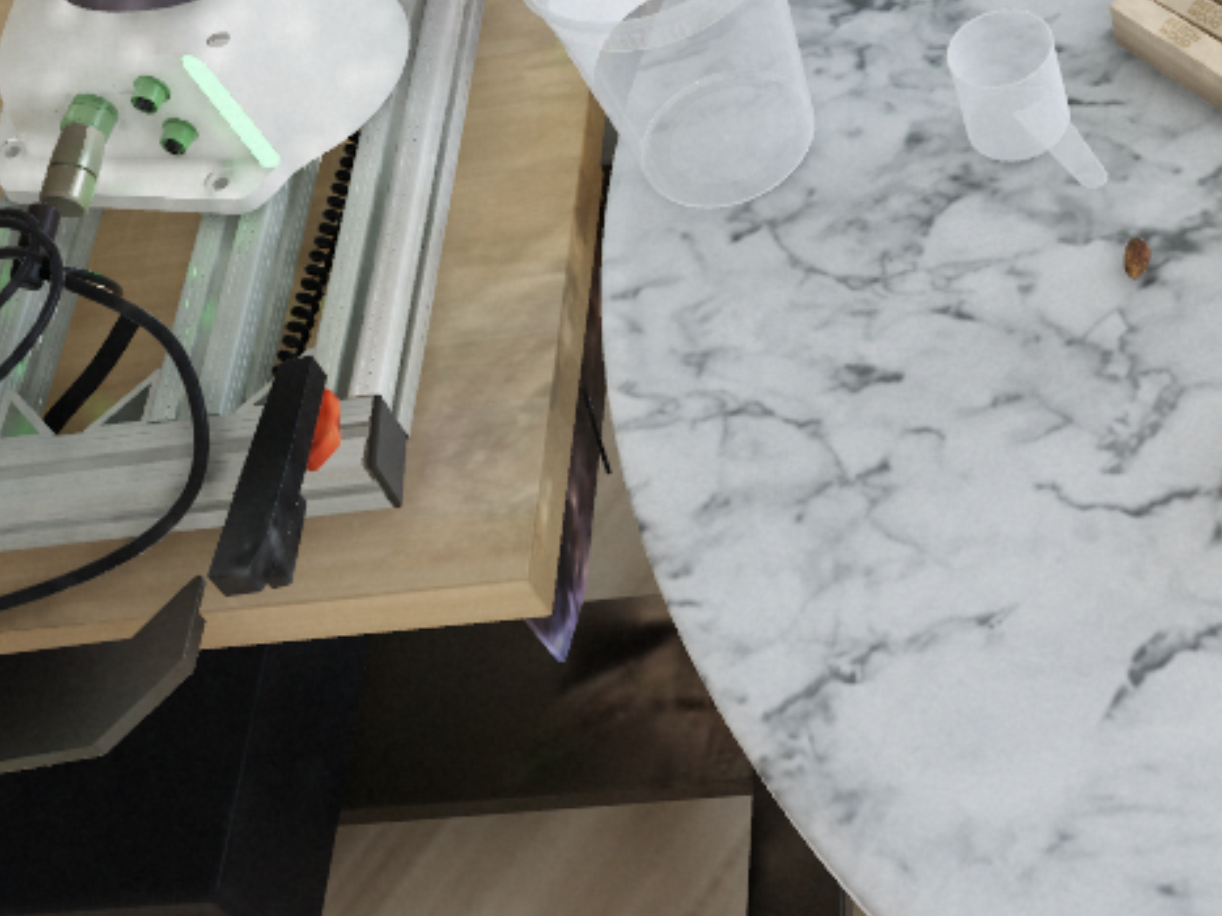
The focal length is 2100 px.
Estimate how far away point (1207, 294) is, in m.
0.867
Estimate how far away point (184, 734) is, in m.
1.473
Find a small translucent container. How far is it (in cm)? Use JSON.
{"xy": [1000, 74], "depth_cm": 95.7}
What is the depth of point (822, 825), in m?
0.770
